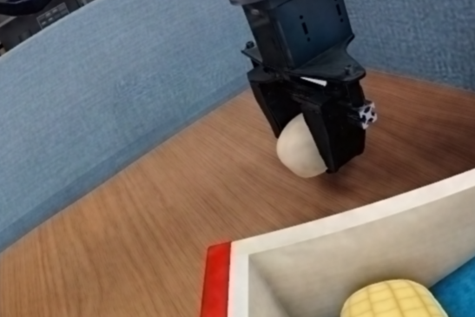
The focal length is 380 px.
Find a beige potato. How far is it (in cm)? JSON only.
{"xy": [306, 163], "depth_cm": 20.6}
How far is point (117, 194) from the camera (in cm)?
30.1
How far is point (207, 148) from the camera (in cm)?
32.0
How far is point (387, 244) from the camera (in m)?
0.096
